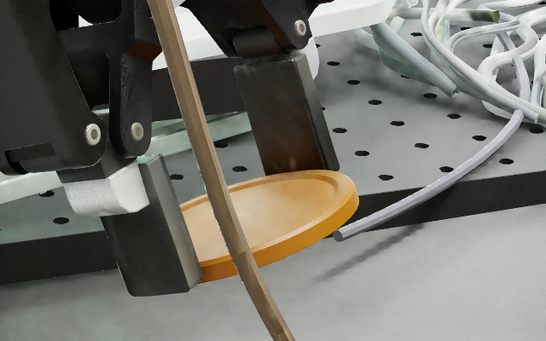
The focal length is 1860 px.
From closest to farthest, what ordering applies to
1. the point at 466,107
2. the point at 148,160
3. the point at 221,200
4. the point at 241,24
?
the point at 221,200, the point at 148,160, the point at 241,24, the point at 466,107

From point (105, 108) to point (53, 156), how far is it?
26.6 cm

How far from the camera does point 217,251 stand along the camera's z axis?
0.49 m

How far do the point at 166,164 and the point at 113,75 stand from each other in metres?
0.27

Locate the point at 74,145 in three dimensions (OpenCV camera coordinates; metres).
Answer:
(-0.047, -0.006, 0.440)

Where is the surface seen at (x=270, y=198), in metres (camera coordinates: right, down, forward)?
(-0.001, 0.008, 0.519)

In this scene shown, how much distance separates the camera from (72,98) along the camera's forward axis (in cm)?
44.0

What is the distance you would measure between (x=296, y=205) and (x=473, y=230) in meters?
0.21

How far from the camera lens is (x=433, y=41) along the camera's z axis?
0.77 m

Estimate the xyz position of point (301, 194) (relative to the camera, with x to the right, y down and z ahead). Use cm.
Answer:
(0.8, 0.7, 51.3)

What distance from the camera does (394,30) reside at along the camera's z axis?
82.6 centimetres

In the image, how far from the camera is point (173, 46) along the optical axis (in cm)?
35.8

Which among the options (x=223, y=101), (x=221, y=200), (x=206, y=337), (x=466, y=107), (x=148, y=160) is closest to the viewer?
(x=221, y=200)

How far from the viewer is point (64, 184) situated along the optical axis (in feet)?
1.53

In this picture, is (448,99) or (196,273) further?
(448,99)

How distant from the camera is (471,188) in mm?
713

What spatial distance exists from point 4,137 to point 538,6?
0.50 metres

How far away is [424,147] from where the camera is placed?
746 mm

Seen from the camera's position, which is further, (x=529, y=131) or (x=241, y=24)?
(x=529, y=131)

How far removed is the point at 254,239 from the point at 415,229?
22.8cm

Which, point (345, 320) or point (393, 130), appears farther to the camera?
point (393, 130)

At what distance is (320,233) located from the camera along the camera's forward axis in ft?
1.59

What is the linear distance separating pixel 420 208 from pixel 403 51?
0.10m
